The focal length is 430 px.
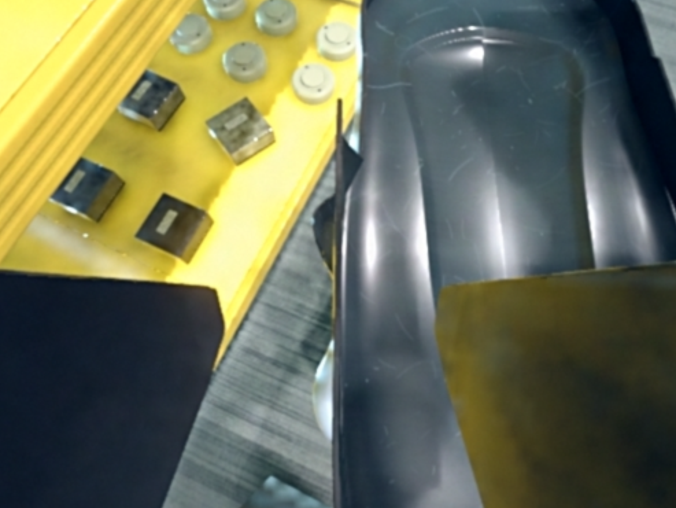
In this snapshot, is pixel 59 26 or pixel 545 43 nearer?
pixel 545 43

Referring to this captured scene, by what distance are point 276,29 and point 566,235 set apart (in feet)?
3.118

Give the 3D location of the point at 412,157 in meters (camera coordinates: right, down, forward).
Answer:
(0.032, -0.042, 0.185)

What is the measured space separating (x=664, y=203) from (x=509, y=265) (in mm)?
67

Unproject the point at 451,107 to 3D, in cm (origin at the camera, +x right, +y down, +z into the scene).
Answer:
(5.4, -6.9, 20.1)

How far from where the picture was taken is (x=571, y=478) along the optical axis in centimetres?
3.8

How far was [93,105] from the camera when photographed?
0.992 ft

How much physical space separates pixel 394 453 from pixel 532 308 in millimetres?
119

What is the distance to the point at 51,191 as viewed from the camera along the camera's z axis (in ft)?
0.981

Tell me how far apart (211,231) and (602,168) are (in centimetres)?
73.7

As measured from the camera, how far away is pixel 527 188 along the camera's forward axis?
0.186 m

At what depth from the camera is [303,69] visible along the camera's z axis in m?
0.907

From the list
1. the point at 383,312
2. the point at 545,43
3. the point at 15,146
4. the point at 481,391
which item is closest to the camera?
the point at 481,391

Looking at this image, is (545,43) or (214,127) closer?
(545,43)

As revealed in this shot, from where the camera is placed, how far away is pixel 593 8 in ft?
0.684

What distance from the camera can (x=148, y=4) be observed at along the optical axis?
0.311m

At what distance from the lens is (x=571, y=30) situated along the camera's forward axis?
0.677ft

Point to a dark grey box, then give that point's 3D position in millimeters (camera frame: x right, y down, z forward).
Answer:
(242, 142), at (-185, -216, 833)

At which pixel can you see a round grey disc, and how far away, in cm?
(339, 36), 92.4 cm
